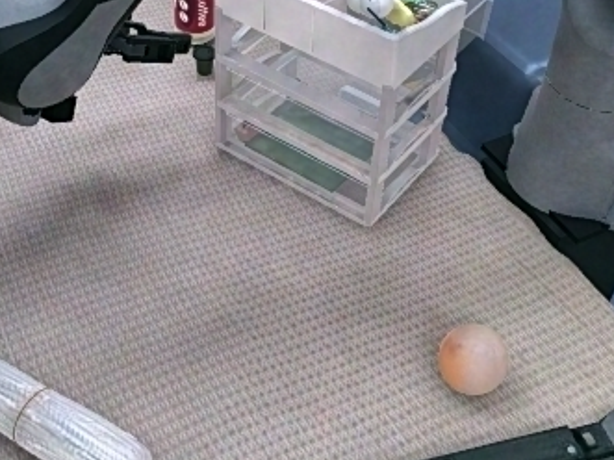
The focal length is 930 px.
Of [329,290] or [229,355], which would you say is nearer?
[229,355]

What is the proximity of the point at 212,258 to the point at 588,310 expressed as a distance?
1.243ft

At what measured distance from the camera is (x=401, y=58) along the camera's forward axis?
2.745 feet

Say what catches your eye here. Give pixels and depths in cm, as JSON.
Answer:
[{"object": "white drawer organizer", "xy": [364, 76], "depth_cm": 86.3}, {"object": "pinkish beige egg", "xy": [475, 362], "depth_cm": 80.8}]

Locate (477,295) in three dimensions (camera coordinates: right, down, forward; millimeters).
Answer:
(171, 64, 933)

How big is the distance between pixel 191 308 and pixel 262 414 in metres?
0.132

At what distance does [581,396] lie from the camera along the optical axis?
85.8 centimetres

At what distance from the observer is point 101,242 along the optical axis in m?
0.953

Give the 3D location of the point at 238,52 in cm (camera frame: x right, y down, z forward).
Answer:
(-7.3, -18.8, 96.9)

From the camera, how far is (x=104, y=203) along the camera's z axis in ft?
3.246

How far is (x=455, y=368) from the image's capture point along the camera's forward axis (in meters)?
0.817

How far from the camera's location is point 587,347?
0.896 m

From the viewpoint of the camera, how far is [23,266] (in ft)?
3.038

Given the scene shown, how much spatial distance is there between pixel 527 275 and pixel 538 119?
0.169 m

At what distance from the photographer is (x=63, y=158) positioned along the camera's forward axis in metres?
1.033

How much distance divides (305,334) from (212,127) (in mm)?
314
